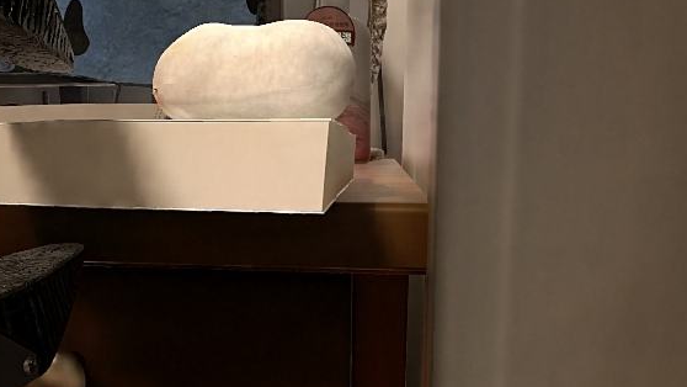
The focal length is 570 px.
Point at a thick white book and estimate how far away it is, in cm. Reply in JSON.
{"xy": [264, 162], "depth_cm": 15.7}
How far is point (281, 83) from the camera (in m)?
0.18
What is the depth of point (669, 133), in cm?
15.0
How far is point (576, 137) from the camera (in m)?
0.15
